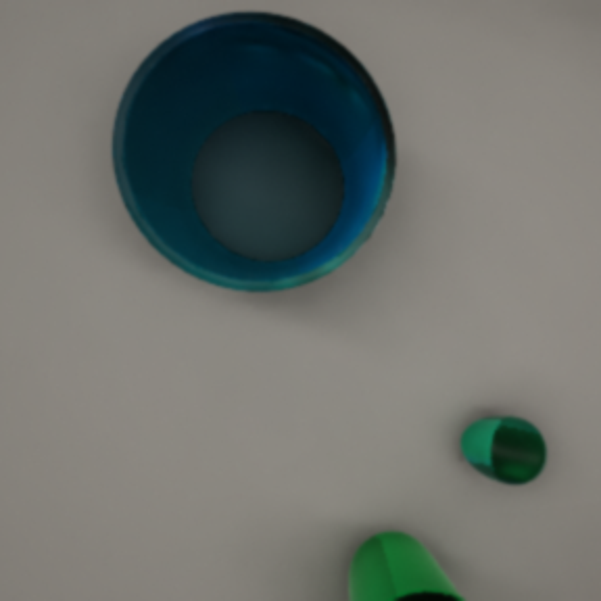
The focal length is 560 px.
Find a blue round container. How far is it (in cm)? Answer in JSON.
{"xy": [207, 159], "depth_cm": 28.3}
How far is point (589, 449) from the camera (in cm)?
31.8
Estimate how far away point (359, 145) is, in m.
0.264
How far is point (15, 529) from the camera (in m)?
0.275
